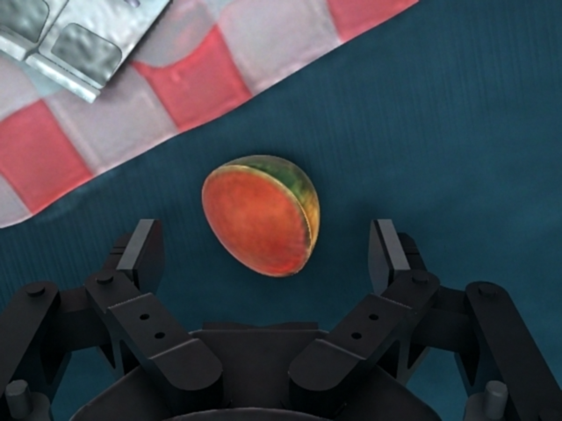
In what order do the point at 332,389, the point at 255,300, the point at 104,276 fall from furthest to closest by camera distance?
the point at 255,300 > the point at 104,276 > the point at 332,389

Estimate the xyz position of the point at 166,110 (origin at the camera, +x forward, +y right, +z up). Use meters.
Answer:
(0.240, -0.049, 0.043)

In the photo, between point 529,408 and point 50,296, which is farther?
point 50,296

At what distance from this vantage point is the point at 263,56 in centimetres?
22.8

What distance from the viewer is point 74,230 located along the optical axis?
26.8cm

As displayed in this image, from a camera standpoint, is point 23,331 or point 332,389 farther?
point 23,331

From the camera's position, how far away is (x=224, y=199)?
0.224 m

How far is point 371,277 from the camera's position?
0.207 metres

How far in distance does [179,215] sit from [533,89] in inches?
6.51

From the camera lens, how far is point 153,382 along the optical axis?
0.428ft

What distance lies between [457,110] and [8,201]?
0.204 m

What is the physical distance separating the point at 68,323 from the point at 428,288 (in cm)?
10.5

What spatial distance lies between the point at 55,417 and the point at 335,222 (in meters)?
0.201

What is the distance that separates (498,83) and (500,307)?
11.8cm

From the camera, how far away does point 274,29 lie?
223 millimetres

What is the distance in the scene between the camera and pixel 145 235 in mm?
193

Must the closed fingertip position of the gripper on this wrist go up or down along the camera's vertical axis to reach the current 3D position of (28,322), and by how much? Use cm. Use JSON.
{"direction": "down", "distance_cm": 1.9}

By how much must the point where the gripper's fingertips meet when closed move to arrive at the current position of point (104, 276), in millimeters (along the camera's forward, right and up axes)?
(-49, -46, -9)

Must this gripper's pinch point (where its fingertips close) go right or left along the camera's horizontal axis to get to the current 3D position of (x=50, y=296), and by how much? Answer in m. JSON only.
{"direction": "left", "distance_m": 0.060}

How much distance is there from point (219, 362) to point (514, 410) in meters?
0.065

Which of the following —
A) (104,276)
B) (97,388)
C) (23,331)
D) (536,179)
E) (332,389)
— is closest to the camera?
(332,389)

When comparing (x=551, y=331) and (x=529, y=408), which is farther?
(x=551, y=331)

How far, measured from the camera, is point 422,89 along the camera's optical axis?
0.237 metres

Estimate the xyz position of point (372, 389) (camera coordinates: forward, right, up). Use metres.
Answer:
(0.128, 0.021, -0.041)

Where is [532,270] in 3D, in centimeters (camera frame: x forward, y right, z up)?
(27.8, 12.4, -3.0)

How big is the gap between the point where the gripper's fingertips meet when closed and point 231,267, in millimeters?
68

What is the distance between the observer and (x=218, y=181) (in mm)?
225
